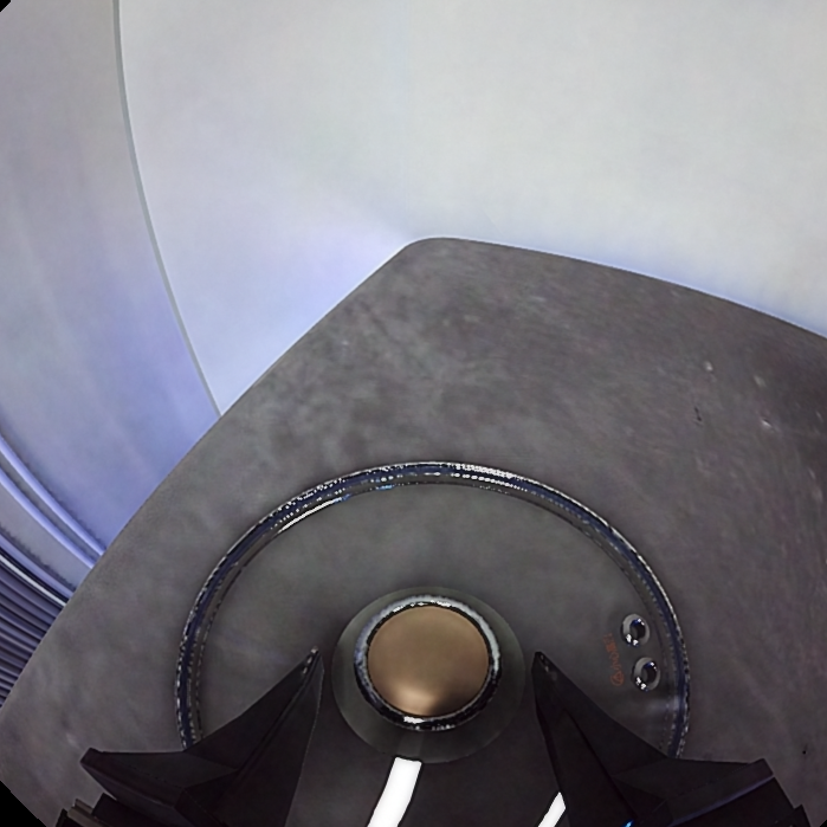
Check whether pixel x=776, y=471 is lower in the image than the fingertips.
No
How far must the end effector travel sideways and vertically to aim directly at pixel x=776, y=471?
263 mm to the right and 12 mm up
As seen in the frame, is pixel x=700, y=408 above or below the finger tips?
Above
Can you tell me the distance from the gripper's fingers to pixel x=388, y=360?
236 mm
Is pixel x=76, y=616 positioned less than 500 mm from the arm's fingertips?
Yes
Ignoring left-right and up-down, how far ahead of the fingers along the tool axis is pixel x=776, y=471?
114 mm
